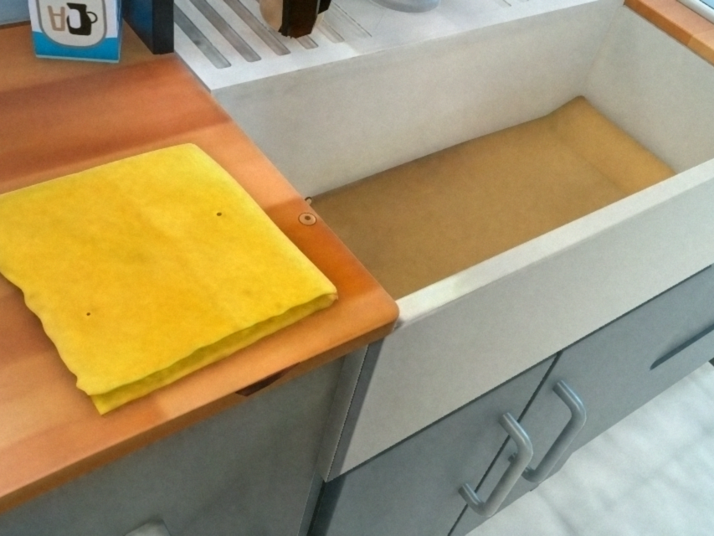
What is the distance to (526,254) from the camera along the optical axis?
366 mm

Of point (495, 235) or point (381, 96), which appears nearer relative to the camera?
point (381, 96)

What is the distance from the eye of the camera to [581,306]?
0.46 m

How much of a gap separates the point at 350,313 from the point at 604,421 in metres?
0.59

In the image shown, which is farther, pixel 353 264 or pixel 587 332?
pixel 587 332

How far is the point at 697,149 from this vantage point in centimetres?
56.4

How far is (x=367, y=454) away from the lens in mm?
410

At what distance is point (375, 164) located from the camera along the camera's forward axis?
1.732 feet

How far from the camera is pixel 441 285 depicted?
1.123 ft

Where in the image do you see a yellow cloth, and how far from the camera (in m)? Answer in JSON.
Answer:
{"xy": [144, 294], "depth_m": 0.290}

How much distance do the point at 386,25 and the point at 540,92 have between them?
0.17 meters

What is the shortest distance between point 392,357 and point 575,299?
0.492 ft

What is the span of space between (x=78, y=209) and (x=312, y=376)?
11.8 cm

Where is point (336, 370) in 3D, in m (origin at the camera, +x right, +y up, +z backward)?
(-0.009, -0.044, -0.334)

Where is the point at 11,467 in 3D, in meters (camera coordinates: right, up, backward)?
(-0.109, -0.063, -0.243)

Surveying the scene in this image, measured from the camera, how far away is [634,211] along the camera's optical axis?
1.324ft

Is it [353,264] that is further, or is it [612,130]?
[612,130]

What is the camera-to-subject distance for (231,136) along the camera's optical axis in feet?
1.23
